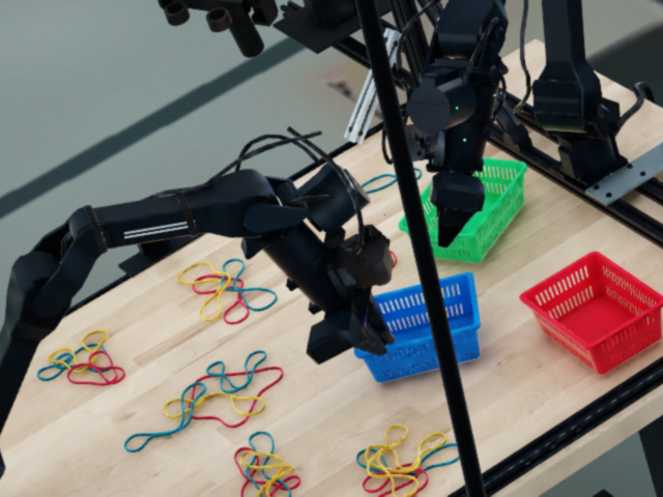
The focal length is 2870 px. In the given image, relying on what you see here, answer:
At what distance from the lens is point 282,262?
3.245 meters

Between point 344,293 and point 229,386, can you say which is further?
point 229,386

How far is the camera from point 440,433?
3.322 m

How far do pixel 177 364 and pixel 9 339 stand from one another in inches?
16.44

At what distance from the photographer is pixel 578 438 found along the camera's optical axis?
127.98 inches

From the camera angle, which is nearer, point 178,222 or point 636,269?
point 178,222

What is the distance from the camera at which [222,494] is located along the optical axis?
3.350m

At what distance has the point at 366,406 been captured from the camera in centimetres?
340.9

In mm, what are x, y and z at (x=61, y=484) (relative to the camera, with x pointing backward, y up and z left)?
(-3451, -284, 325)

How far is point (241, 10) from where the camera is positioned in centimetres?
386.6

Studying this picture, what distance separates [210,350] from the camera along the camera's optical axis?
358.8 centimetres

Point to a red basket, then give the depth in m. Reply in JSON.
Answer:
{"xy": [614, 338], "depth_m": 3.304}

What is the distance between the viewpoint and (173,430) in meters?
3.466

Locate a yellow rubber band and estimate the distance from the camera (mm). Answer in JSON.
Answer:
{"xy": [368, 465], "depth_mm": 3302}

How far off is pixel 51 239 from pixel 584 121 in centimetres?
71.4

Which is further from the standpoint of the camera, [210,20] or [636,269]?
[210,20]

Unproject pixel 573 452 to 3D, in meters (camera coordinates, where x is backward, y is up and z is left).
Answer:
(-3.244, -0.231, -0.274)

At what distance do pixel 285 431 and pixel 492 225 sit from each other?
392mm

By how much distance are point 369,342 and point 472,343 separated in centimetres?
15.7
